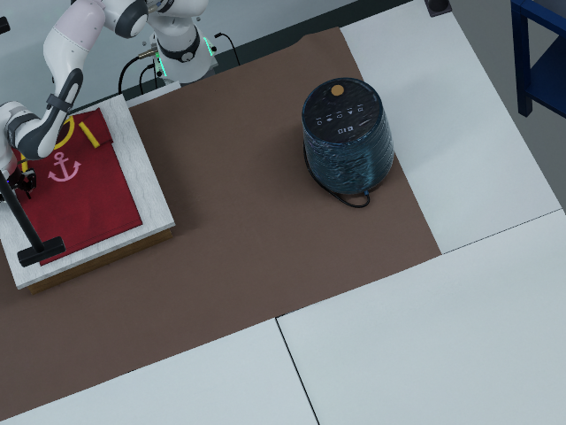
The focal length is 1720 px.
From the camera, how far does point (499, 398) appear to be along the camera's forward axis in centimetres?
428.4

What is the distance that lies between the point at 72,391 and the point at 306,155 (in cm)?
90.7

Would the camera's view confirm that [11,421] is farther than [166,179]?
No

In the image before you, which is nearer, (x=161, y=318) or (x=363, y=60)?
(x=161, y=318)

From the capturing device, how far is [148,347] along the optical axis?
14.762 feet

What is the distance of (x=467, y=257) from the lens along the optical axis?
449.3 centimetres

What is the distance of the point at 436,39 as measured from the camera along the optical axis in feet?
15.90

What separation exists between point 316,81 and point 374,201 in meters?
0.43

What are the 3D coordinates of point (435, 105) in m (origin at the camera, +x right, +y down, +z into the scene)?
(0.420, -0.293, 4.738)

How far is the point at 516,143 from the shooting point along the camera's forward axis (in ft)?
15.22

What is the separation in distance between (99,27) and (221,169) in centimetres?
59.0

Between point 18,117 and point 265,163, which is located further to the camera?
point 265,163

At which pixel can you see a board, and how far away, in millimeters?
(141, 193), 4616 millimeters

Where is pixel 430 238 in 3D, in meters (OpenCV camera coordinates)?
(0.388, 0.069, 4.534)

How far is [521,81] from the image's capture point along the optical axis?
538.4 centimetres

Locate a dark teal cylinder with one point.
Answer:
[364,154]

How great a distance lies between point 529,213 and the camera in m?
4.53

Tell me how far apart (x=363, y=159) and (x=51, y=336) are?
94.9 cm

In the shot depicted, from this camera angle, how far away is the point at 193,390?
441.5 centimetres
